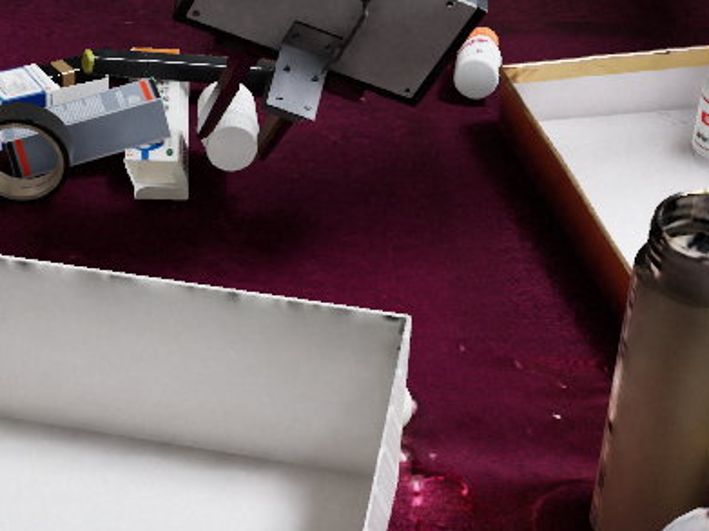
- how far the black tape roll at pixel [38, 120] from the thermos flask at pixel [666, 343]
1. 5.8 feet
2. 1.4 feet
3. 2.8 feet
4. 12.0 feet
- 2.
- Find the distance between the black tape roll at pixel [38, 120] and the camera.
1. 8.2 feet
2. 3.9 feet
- 2.
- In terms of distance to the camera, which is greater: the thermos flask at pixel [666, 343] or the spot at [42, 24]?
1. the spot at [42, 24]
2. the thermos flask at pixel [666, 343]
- 1.
